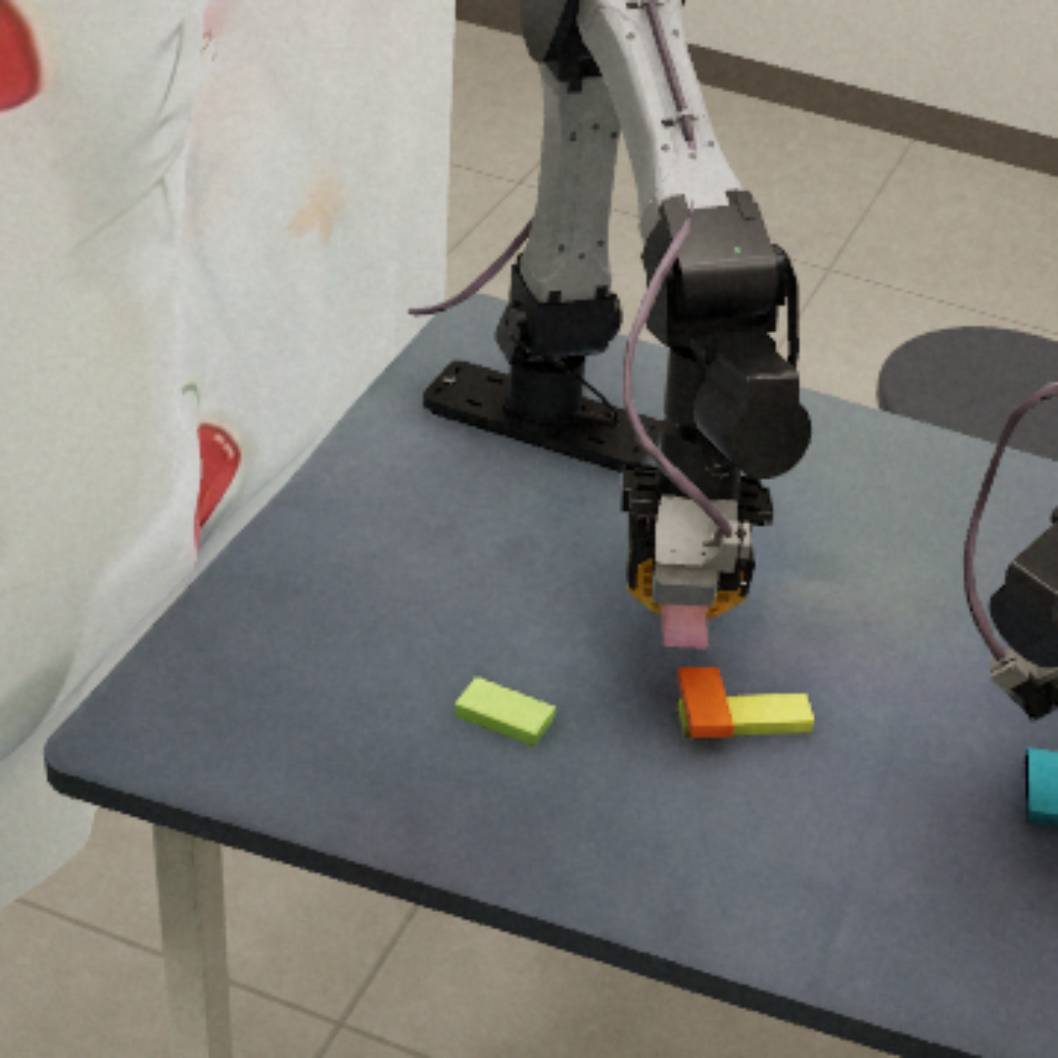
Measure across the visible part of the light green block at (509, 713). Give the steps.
Physical size: about 6.6 cm
Edges: (461, 695), (549, 728)
Apparent size = sqrt((549 - 461)^2 + (728 - 695)^2) = 94 px
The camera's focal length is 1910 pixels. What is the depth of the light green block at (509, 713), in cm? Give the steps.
Depth = focal length * physical size / apparent size = 1910 * 6.6 / 94 = 134.1 cm
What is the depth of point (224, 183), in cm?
141.6
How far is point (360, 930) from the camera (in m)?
2.11
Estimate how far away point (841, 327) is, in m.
3.24
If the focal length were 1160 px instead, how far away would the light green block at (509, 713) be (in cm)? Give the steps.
Depth = focal length * physical size / apparent size = 1160 * 6.6 / 94 = 81.4 cm
